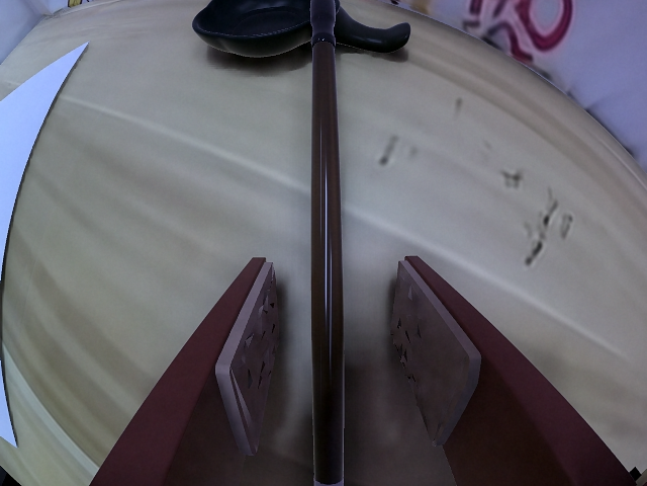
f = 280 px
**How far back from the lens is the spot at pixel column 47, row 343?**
Roughly 7.1 cm

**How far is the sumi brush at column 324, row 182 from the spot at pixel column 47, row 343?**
Roughly 13.2 cm

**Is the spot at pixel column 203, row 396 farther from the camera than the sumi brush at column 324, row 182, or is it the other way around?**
The sumi brush at column 324, row 182

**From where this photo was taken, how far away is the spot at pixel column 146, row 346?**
Roughly 7.5 cm

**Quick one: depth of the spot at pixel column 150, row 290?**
Roughly 8.0 cm

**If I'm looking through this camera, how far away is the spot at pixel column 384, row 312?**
Roughly 8.0 cm

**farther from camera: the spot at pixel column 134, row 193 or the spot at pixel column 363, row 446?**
The spot at pixel column 134, row 193

